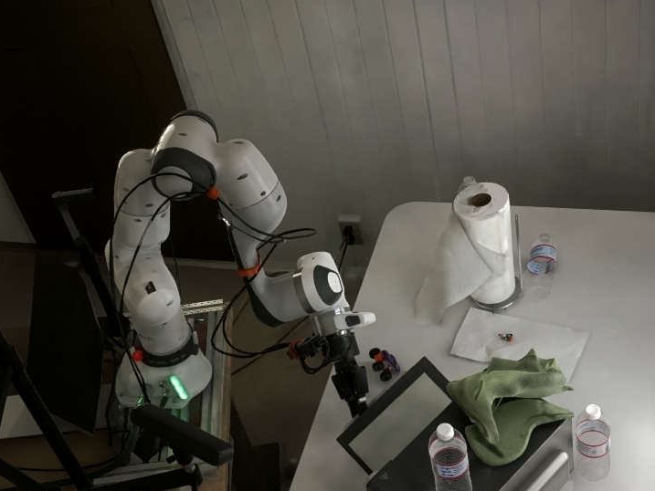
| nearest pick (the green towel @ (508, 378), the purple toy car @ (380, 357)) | green towel |
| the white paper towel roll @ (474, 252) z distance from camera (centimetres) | 237 |
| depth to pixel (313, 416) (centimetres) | 331 |
